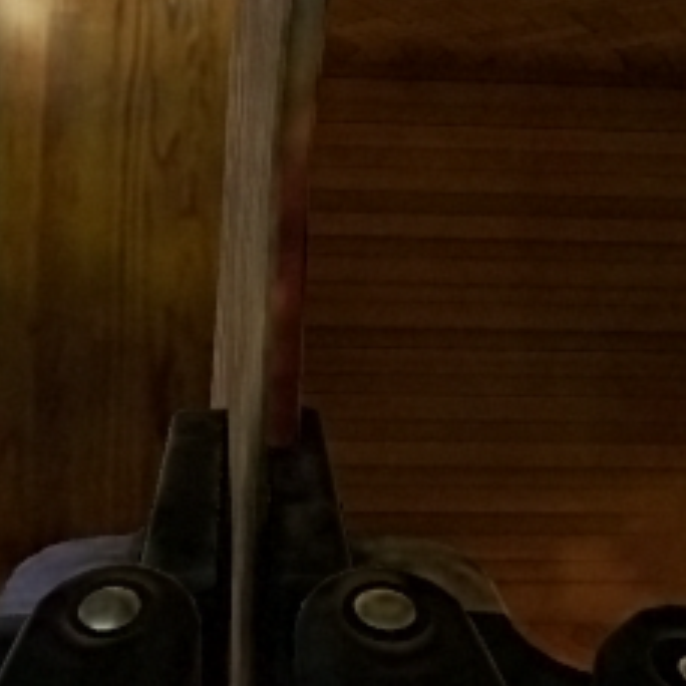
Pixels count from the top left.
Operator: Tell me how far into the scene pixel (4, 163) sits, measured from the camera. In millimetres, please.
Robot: approximately 1041 mm
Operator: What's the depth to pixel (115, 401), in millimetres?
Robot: approximately 1103 mm
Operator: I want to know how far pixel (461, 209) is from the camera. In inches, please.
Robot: approximately 15.6 in
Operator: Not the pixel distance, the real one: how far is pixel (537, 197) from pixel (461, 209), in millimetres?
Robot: approximately 41 mm
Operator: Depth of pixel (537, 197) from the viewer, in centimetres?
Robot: approximately 40.3 cm
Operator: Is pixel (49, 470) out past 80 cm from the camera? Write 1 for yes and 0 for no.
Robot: 1
